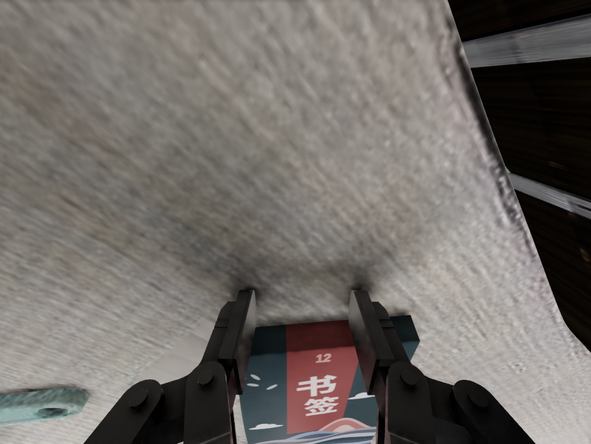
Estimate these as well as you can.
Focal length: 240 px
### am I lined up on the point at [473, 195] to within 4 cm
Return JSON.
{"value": false}

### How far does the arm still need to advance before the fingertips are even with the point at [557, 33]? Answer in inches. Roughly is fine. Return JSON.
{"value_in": 10}

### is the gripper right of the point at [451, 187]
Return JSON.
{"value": false}

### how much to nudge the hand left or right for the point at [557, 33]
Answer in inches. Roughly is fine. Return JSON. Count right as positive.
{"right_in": 12}

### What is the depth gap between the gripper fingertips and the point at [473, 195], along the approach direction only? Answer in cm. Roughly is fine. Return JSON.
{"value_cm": 1}

